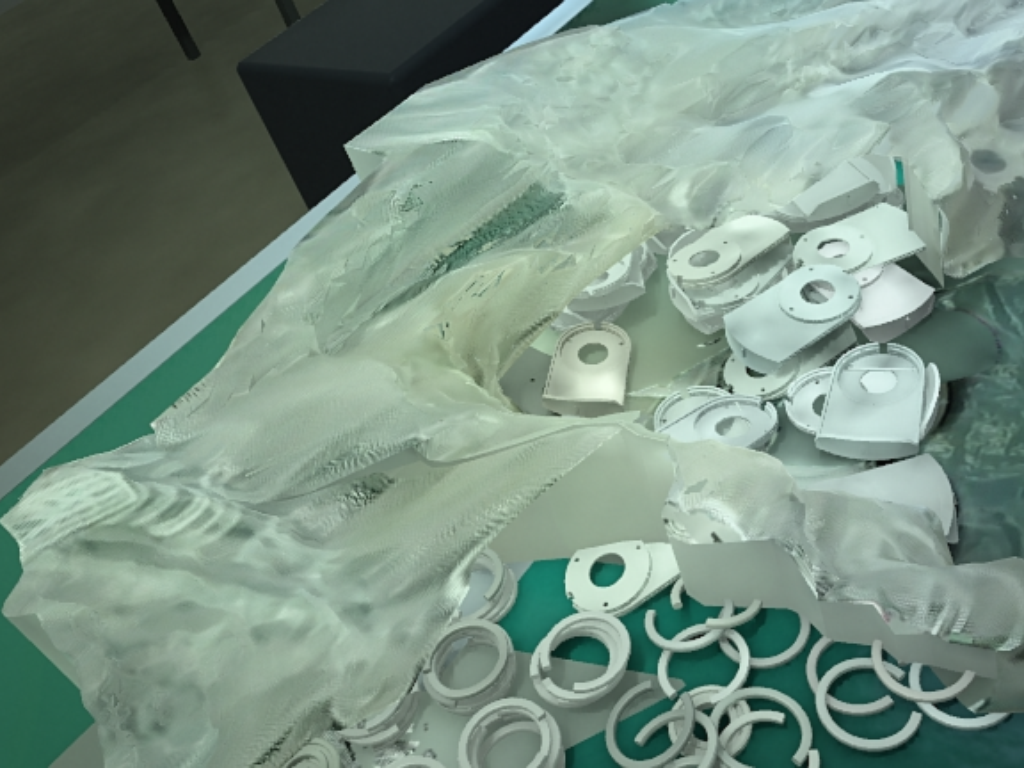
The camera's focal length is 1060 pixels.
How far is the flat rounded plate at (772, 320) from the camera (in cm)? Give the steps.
Real size ≈ 9.1 cm
Edges: (734, 354), (854, 278)
Size in pixels = sqrt((854 - 734)^2 + (354 - 278)^2) = 142 px
Depth = focal length * real size / size in pixels = 1060 * 9.1 / 142 = 67.9 cm
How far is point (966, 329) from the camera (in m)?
0.66
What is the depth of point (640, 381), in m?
0.71
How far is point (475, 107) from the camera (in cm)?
70.6
